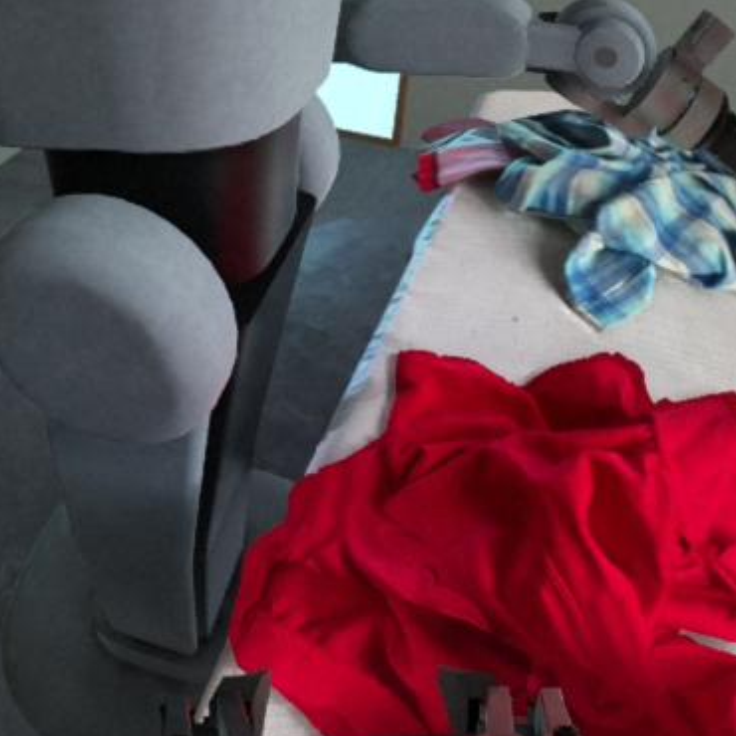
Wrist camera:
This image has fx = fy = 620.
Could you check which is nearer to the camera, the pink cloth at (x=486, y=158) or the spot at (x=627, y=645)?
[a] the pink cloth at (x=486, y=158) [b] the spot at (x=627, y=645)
b
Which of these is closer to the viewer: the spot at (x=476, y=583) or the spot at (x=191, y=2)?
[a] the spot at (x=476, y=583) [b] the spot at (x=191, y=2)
b
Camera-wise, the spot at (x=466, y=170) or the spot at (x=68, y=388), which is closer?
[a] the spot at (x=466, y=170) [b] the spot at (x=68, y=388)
b
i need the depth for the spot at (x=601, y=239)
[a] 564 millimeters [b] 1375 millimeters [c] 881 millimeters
a
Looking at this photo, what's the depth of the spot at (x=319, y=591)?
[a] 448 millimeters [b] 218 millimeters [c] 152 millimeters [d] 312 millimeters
d
